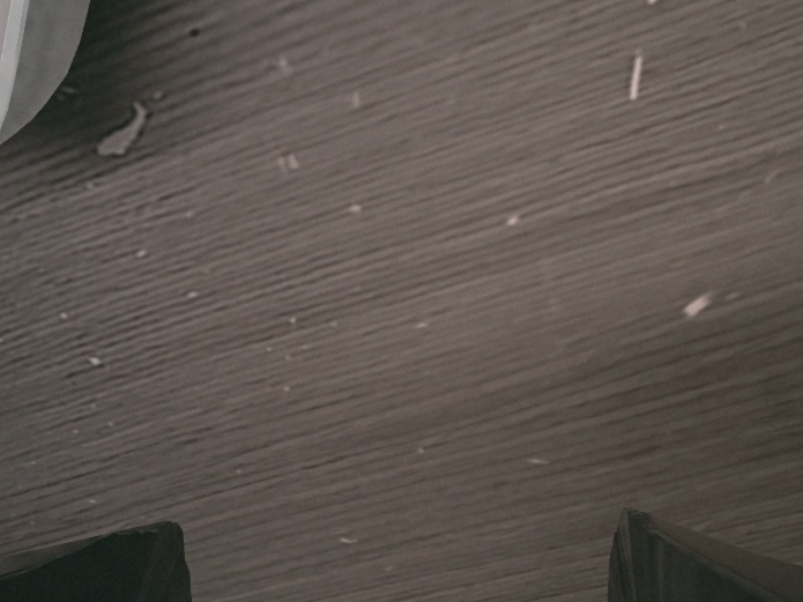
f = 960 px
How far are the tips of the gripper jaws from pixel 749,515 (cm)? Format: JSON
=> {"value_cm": 16.0}
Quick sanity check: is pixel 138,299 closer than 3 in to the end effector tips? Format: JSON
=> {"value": false}
